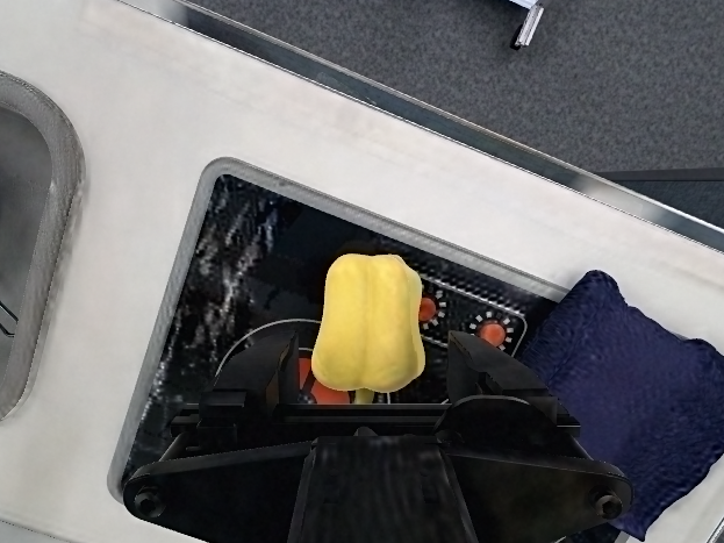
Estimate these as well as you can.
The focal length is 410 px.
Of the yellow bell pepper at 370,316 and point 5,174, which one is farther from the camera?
Point 5,174.
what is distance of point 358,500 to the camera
Approximately 65 mm.
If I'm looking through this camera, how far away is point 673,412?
Approximately 191 mm.
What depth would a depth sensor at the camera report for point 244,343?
Approximately 203 mm.
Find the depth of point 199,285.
Approximately 197 mm.
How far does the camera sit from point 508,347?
Approximately 204 mm.
